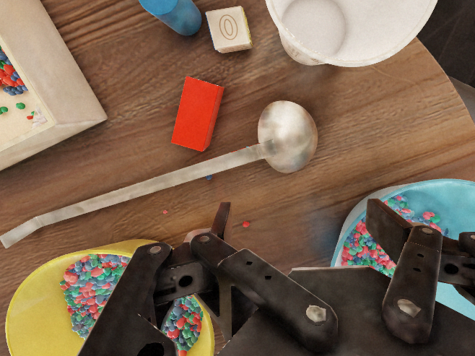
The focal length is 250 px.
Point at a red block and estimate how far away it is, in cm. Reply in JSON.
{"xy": [193, 109], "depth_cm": 21.3}
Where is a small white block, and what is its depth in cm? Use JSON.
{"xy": [227, 23], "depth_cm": 20.0}
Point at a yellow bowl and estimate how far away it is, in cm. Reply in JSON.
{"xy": [30, 329], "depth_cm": 22.3}
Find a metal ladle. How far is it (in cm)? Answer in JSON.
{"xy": [298, 146], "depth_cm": 19.9}
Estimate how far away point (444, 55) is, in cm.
122.8
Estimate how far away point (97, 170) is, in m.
0.252
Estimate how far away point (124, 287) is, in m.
0.078
